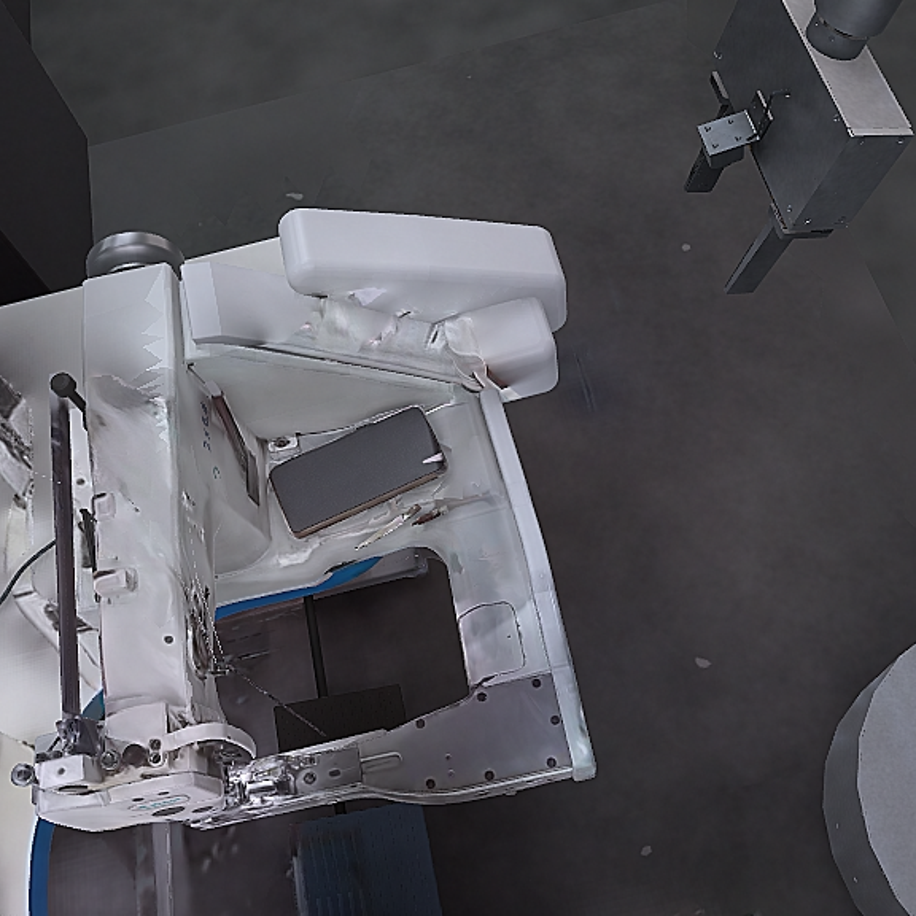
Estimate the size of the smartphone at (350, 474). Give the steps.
Actual size ≈ 16.5 cm
Endpoints: (279, 506), (435, 436)
Apparent size = √((435 - 279)² + (506 - 436)²) = 171 px
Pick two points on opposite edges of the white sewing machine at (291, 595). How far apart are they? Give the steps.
Actual size ≈ 47.1 cm
Endpoints: (272, 273), (305, 807)
Apparent size = √((305 - 272)² + (807 - 273)²) = 535 px
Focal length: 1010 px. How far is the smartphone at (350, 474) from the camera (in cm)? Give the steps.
Distance from the camera = focal length · actual size / apparent size = 1010 · 16.5 / 171 = 97.5 cm
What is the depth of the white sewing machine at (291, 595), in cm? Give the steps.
Distance from the camera = focal length · actual size / apparent size = 1010 · 47.1 / 535 = 88.9 cm
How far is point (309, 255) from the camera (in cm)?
90.5
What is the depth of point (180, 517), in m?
0.768
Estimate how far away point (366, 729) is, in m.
1.631
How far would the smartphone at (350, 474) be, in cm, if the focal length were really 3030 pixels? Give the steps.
Distance from the camera = focal length · actual size / apparent size = 3030 · 16.5 / 171 = 292.4 cm
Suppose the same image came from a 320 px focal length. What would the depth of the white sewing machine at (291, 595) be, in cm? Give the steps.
Distance from the camera = focal length · actual size / apparent size = 320 · 47.1 / 535 = 28.2 cm
